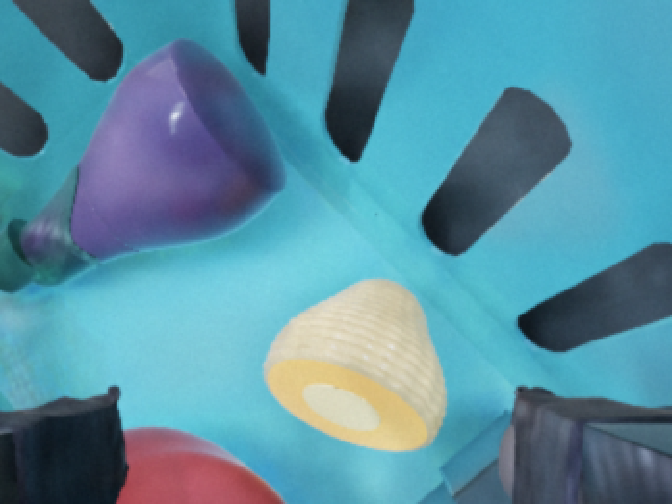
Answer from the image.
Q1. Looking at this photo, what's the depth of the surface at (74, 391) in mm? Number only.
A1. 186

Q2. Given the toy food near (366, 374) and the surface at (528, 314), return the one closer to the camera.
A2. toy food near (366, 374)

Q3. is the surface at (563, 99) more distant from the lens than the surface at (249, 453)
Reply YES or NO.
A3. NO.

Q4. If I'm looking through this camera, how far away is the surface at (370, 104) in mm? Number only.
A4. 193

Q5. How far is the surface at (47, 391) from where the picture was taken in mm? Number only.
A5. 187

